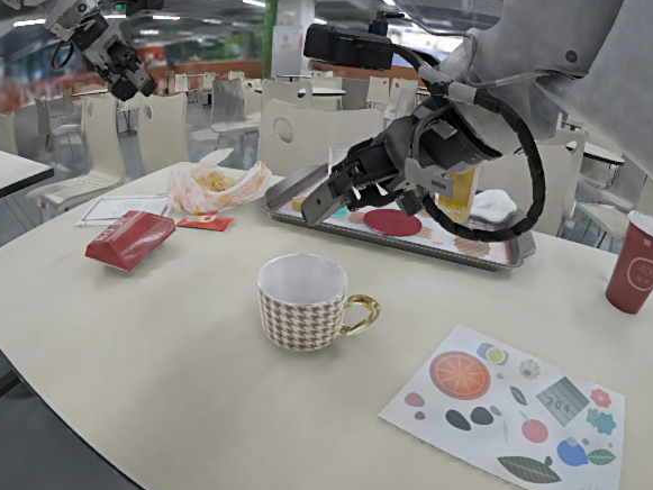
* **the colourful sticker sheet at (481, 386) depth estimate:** 27.5 cm.
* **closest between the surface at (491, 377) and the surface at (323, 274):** The surface at (491, 377).
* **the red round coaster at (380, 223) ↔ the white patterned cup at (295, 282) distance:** 22.0 cm.
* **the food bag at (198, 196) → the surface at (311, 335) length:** 33.0 cm.
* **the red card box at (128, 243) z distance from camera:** 40.2 cm.
